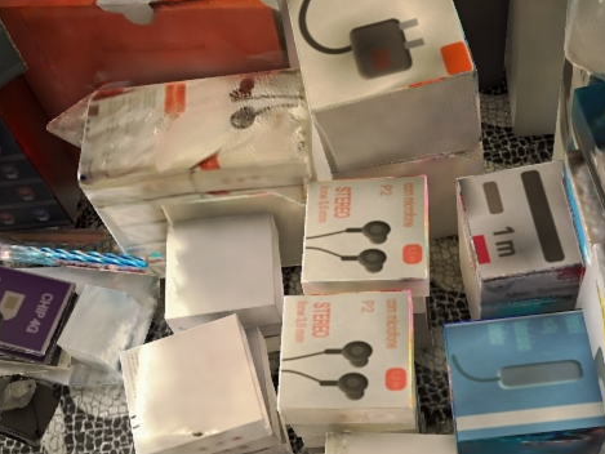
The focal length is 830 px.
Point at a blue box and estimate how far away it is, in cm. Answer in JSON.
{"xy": [530, 446], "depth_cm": 44.0}
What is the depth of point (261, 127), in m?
0.526
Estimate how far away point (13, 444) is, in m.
0.578
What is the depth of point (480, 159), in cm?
53.3
